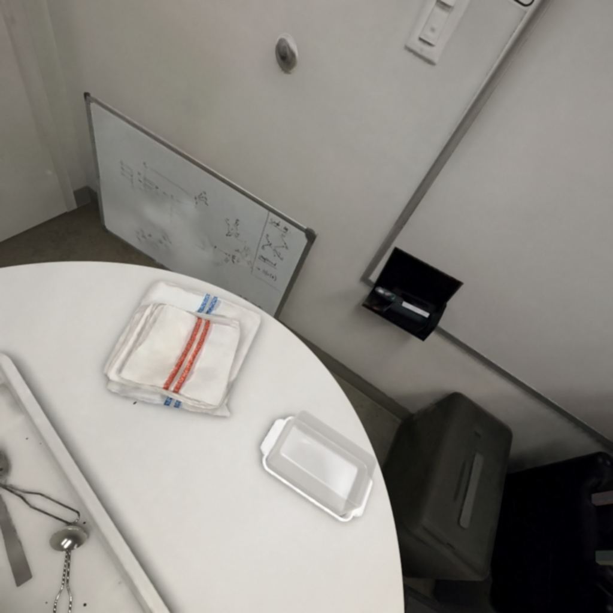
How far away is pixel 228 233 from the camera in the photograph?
48.61 inches

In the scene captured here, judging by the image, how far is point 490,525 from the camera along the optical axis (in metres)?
0.924

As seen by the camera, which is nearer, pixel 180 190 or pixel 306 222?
pixel 306 222

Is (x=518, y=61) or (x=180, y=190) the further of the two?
(x=180, y=190)

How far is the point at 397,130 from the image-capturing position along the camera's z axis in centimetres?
78.9

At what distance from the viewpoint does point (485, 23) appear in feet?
2.007

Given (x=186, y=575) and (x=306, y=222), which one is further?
(x=306, y=222)

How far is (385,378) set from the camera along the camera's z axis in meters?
1.348

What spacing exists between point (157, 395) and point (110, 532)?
0.584 feet

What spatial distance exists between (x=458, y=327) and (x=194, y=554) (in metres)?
0.860

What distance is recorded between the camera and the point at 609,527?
0.807 meters

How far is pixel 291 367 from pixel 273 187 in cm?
63.9

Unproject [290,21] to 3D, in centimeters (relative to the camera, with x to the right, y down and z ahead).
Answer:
(-3.6, -62.5, 76.4)

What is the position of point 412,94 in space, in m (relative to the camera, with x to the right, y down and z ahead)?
(0.223, -0.445, 0.732)

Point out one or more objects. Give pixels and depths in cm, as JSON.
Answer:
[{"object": "folded towel", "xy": [199, 359], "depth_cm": 55.8}, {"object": "wire-handled utensil", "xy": [3, 460], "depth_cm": 43.0}, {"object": "small steel utensil", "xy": [62, 539], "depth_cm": 41.1}, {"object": "butter dish", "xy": [275, 430], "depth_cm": 54.7}, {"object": "metal utensil", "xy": [18, 563], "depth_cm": 39.1}]

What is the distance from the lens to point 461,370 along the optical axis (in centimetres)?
112.9

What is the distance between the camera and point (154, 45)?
96.8 centimetres

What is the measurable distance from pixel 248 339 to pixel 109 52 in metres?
1.066
